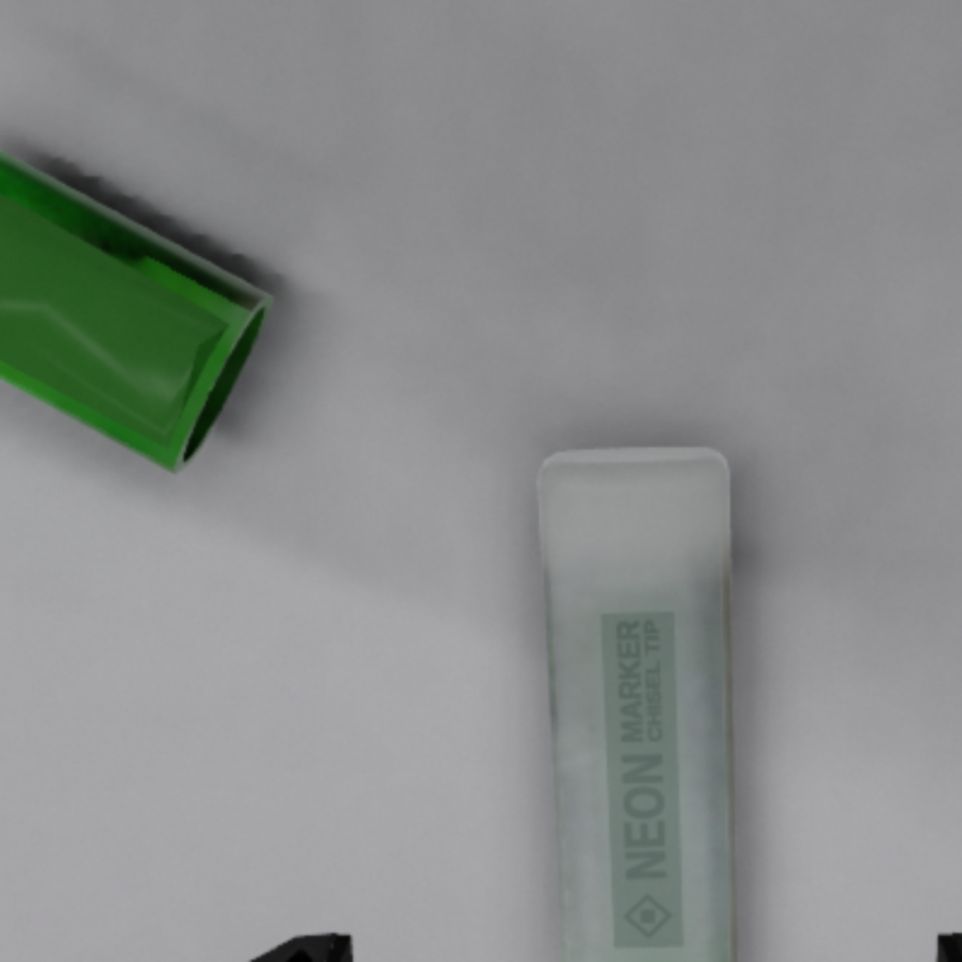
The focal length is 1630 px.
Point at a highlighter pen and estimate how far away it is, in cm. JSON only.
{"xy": [624, 557], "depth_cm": 19.9}
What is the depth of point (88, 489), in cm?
21.1
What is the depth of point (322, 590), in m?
0.215
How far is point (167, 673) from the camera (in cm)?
21.8
